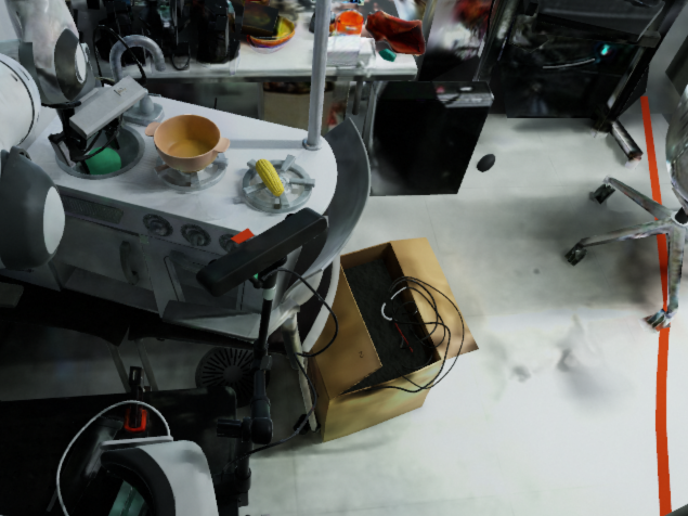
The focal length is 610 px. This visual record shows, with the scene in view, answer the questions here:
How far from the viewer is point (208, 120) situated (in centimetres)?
114.1

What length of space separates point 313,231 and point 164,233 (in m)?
0.461

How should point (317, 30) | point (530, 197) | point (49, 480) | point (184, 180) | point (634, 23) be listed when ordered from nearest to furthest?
point (49, 480), point (317, 30), point (184, 180), point (634, 23), point (530, 197)

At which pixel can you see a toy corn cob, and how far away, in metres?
(278, 189), 1.099 metres

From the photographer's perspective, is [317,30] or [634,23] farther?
[634,23]

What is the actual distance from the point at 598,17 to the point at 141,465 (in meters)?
1.978

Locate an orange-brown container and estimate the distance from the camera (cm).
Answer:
[203,141], 116.7 cm

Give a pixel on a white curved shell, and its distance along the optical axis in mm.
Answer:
[165,465], 777 mm

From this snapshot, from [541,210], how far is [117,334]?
1711 mm

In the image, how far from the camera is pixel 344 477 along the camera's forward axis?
1719mm

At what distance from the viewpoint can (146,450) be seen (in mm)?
794

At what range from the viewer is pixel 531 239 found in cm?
236.6

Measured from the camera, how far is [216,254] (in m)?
1.163

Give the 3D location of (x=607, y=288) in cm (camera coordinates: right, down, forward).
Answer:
(96.2, 11.4, 225.6)

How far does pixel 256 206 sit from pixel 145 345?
981mm

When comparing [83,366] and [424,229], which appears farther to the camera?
[424,229]

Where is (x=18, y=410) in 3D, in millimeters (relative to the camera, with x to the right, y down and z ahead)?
(-524, 245, 969)

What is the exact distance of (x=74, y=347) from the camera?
187.1 centimetres

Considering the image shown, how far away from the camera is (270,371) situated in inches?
74.71

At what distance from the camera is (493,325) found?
6.885ft
